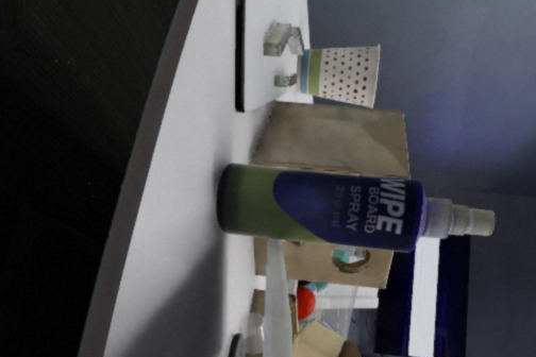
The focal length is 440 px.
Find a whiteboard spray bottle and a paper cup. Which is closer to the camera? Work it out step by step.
Whiteboard spray bottle: at (313, 214), depth ≈ 29.1 cm
Paper cup: at (337, 68), depth ≈ 62.1 cm
Depths: 29.1 < 62.1
Closer: whiteboard spray bottle
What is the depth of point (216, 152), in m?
0.289
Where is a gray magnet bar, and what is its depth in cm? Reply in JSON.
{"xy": [281, 40], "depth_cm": 36.9}
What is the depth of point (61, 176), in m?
1.356
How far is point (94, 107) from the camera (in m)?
1.492
